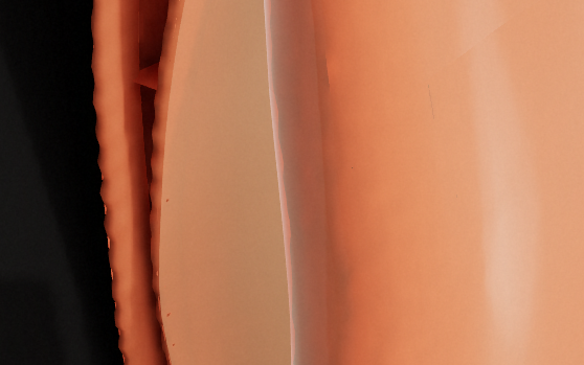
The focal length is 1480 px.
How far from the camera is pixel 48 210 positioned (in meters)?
0.135

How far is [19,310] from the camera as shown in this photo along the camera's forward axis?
13.5cm

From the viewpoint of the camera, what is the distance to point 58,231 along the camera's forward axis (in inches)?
5.36

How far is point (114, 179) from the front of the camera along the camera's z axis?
0.415 feet

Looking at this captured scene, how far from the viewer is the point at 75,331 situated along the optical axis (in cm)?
14.0

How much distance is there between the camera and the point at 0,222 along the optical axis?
0.433 ft

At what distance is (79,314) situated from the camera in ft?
0.458

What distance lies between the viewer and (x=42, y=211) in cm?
13.4

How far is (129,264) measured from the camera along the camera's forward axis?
13.2cm
